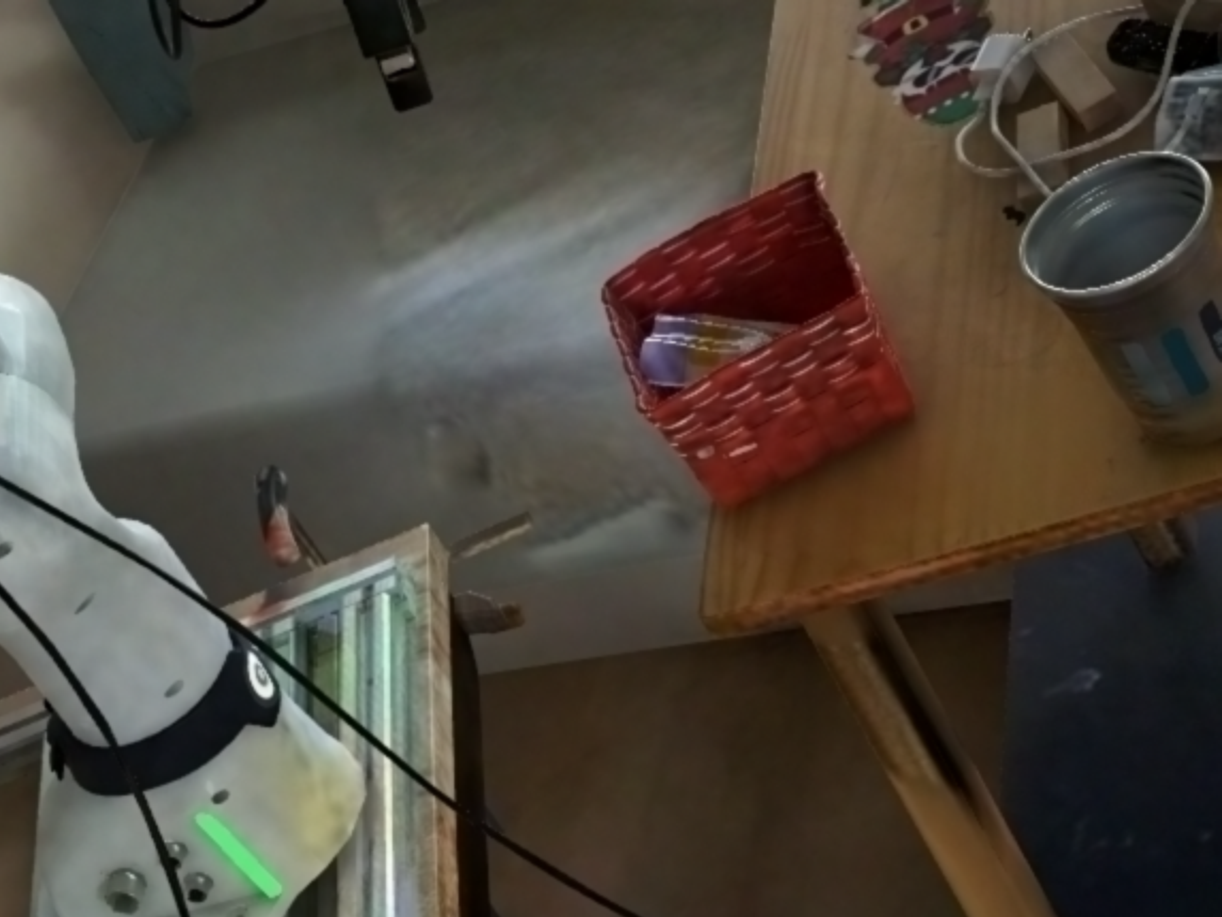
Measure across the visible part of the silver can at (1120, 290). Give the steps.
Physical span ≈ 11.8 cm
Edge pixels: (1120, 157), (1120, 398)
Apparent span = 398 - 157 = 241 px
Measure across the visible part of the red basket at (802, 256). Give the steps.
Physical span ≈ 13.3 cm
Edge pixels: (635, 401), (869, 292)
Apparent span = √((869 - 635)² + (401 - 292)²) = 258 px
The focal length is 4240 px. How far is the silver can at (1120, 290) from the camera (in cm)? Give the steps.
Depth = focal length · physical span / apparent span = 4240 · 11.8 / 241 = 207.6 cm
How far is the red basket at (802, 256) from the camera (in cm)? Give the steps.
Depth = focal length · physical span / apparent span = 4240 · 13.3 / 258 = 218.6 cm
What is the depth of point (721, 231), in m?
2.272
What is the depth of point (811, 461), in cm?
221.7
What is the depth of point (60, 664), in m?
2.193
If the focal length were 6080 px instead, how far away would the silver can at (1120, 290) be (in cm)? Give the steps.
Depth = focal length · physical span / apparent span = 6080 · 11.8 / 241 = 297.7 cm
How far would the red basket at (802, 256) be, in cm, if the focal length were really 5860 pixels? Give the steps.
Depth = focal length · physical span / apparent span = 5860 · 13.3 / 258 = 302.1 cm
